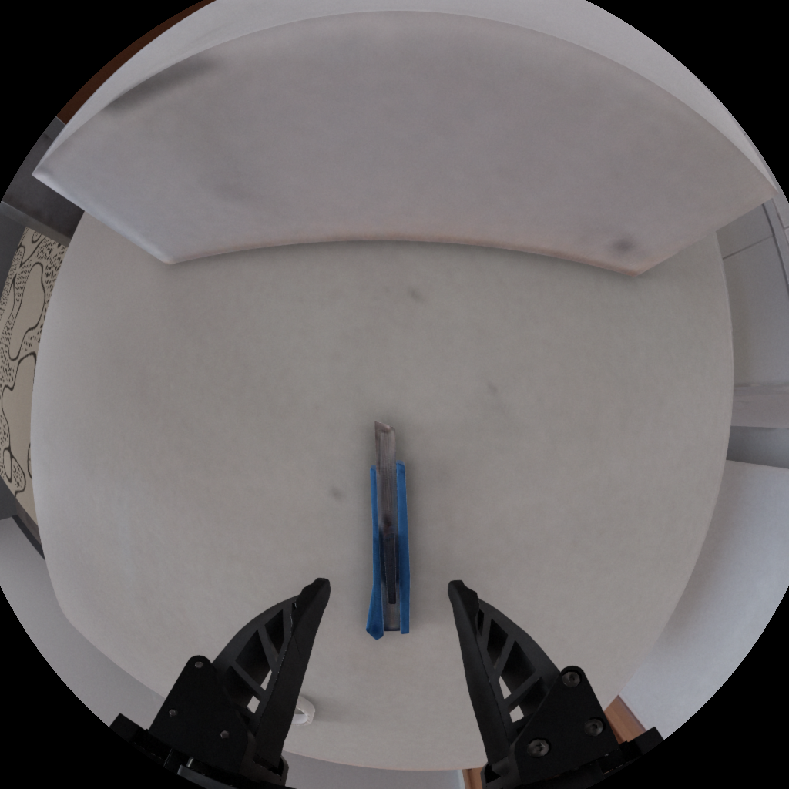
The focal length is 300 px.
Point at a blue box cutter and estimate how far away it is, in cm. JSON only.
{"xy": [393, 488], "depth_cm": 14.5}
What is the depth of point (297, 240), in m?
0.155
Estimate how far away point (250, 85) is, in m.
0.050
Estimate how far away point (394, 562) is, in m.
0.138
